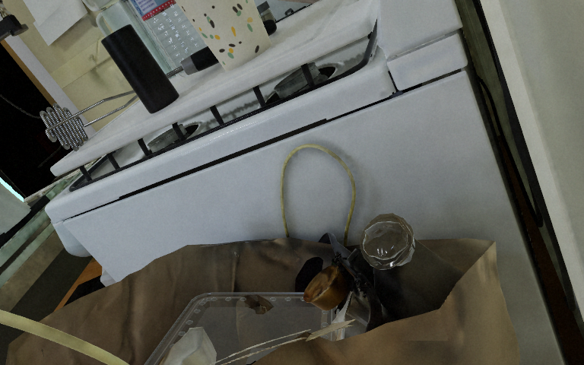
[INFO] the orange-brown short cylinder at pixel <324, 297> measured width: 41 millimeters
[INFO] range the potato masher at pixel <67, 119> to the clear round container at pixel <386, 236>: 407 millimeters
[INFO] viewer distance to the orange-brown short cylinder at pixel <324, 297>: 416 millimeters
